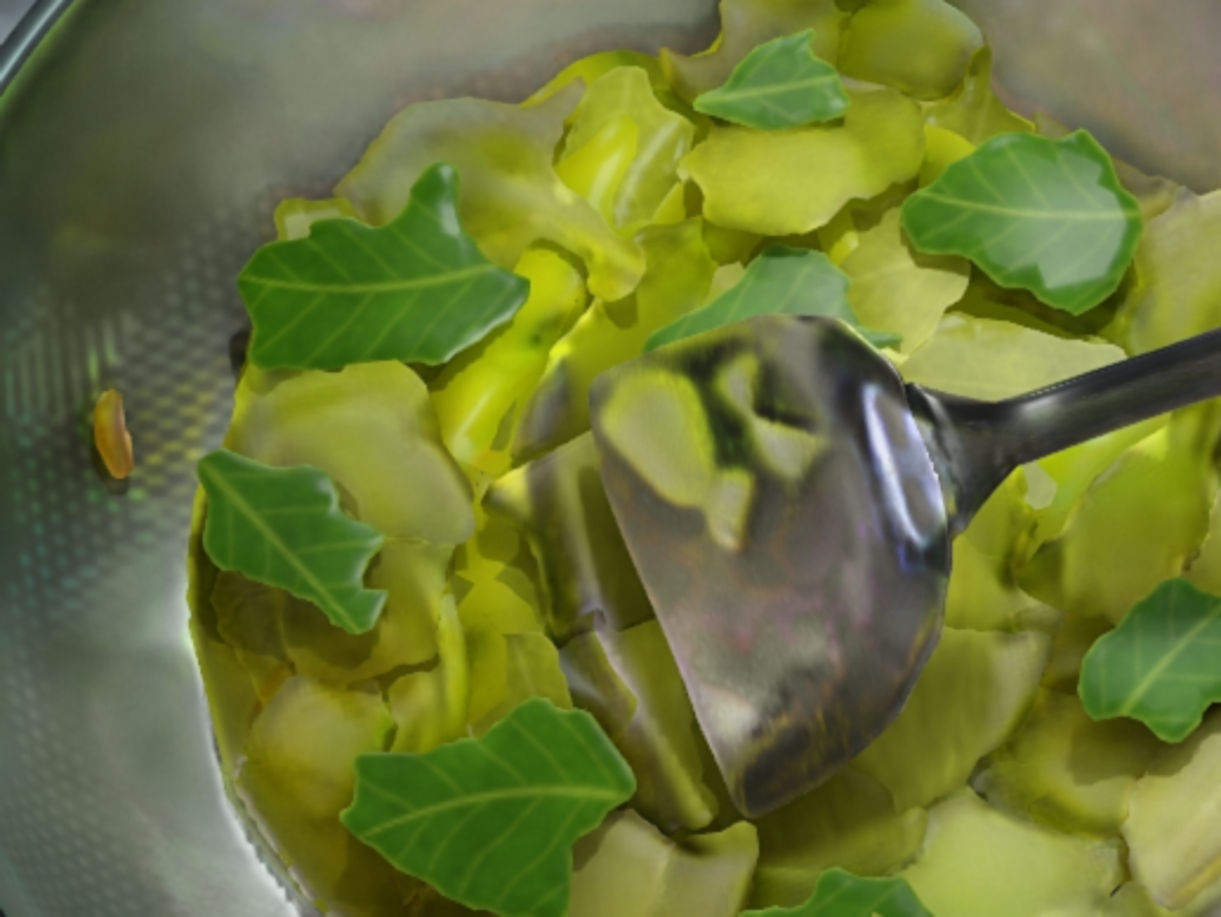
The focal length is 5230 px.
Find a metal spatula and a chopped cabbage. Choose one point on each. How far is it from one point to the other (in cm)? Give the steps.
Metal spatula: pixel (788, 628), depth ≈ 95.0 cm
Chopped cabbage: pixel (1097, 550), depth ≈ 97.7 cm
Gap across the image ≈ 5.9 cm
Depth gap = 97.7 − 95.0 = 2.7 cm
Total distance = √(gap across the image² + depth gap²) = √(5.9² + 2.7²) = 6.5 cm
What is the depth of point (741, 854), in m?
0.963
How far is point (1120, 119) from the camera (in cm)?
103.3
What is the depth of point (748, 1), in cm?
103.8
